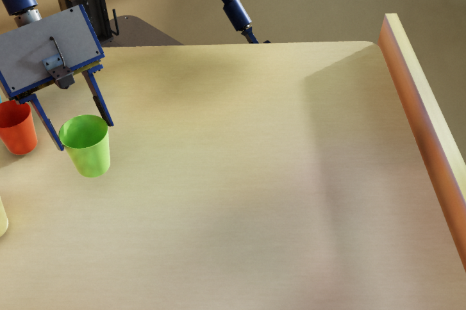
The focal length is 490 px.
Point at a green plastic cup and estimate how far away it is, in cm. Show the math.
Position in the image: (77, 134)
Opposite edges: (76, 116), (104, 173)
Apparent span = √((104 - 76)² + (173 - 116)²) = 64 px
True span ≈ 10.2 cm
Distance = focal length · true span / apparent span = 490 · 10.2 / 64 = 78.1 cm
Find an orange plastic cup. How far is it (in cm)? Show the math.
Position in the image: (20, 139)
Opposite edges: (1, 103), (34, 148)
Apparent span = √((34 - 1)² + (148 - 103)²) = 56 px
True span ≈ 10.2 cm
Distance = focal length · true span / apparent span = 490 · 10.2 / 56 = 89.2 cm
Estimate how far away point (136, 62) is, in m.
1.132
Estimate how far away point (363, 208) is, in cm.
84.1
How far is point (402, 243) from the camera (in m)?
0.793
